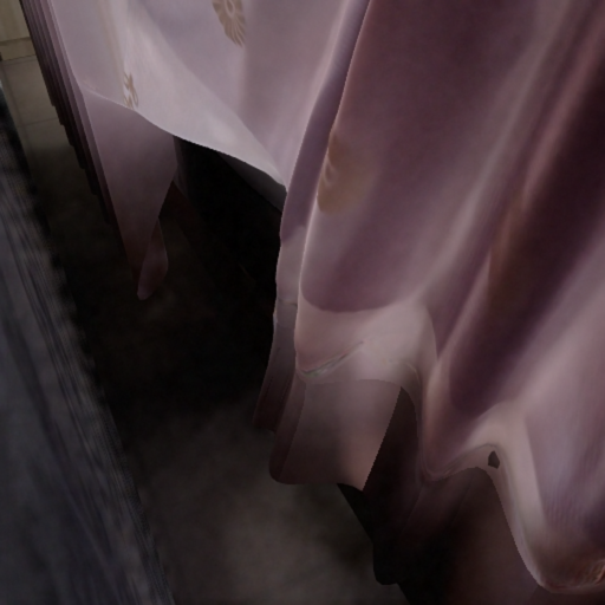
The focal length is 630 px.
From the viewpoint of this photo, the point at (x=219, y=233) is 40.3 inches away.
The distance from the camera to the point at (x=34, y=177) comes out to 73.1 inches.
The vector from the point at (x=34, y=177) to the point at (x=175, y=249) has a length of 23.7 inches.
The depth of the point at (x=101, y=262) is 60.5 inches.
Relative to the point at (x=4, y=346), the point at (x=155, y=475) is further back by 36.5 inches.
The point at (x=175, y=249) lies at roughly 61.7 inches from the camera.
